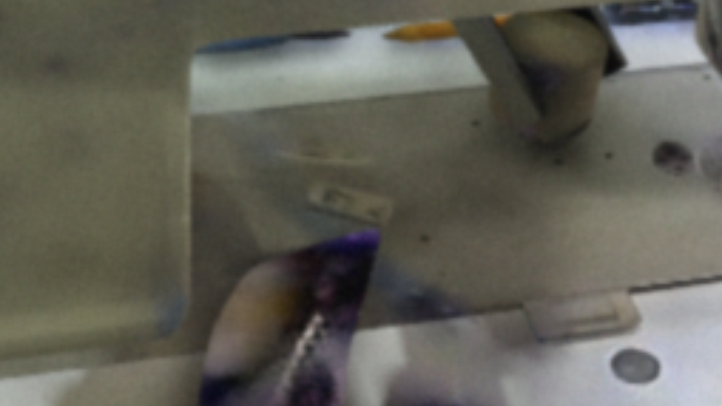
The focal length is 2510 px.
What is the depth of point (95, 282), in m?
1.211
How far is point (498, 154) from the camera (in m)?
1.382
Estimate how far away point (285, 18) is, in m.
1.168
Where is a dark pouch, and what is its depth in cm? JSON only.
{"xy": [265, 384], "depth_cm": 119.4}
